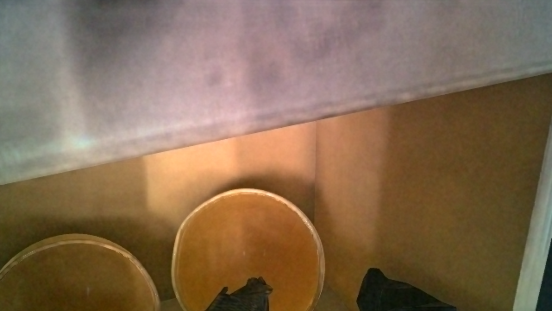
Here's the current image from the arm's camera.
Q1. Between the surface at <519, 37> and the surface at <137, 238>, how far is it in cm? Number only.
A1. 12.6

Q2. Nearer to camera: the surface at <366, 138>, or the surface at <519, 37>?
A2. surface at <519, 37>

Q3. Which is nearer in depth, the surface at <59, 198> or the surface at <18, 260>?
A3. surface at <18, 260>

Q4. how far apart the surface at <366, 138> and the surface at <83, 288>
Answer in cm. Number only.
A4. 9.1

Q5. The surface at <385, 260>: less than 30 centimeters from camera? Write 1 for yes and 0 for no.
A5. 1

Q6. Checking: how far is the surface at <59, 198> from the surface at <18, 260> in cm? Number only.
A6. 2.6

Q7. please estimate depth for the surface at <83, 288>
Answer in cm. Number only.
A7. 16.2

